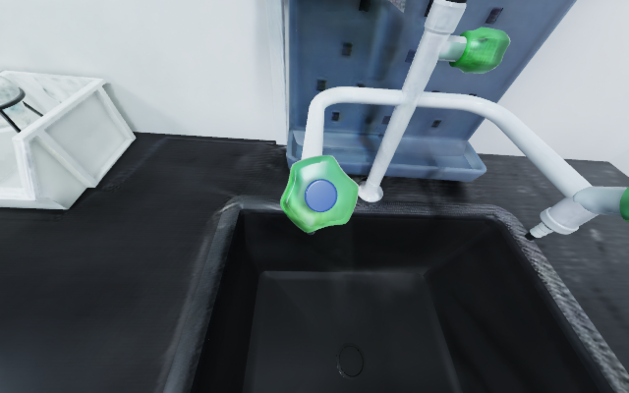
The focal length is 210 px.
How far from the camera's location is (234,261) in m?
0.407

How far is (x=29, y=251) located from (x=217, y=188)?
25.6cm

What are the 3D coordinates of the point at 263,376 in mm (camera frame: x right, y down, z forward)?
(-114, 406, 476)

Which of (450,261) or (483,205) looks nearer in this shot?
(483,205)

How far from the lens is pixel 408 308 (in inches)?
23.36

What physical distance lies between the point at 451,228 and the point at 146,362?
1.819 feet

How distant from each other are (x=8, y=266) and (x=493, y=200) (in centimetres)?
80.1

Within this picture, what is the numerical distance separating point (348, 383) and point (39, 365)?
0.516m

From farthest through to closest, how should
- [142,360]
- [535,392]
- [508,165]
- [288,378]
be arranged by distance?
1. [508,165]
2. [288,378]
3. [535,392]
4. [142,360]

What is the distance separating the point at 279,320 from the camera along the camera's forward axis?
1.794 feet

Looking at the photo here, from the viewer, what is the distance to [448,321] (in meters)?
0.544

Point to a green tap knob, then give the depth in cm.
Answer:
(489,47), 22.2 cm

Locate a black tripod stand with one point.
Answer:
(4, 105)

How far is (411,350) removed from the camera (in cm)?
53.4

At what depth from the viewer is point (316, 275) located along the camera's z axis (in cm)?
61.8

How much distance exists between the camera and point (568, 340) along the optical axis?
0.313 m

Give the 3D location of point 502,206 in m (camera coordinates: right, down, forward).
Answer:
(0.385, 0.021, 0.432)

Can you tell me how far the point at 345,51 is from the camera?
33.6cm

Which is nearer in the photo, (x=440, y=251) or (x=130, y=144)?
(x=130, y=144)
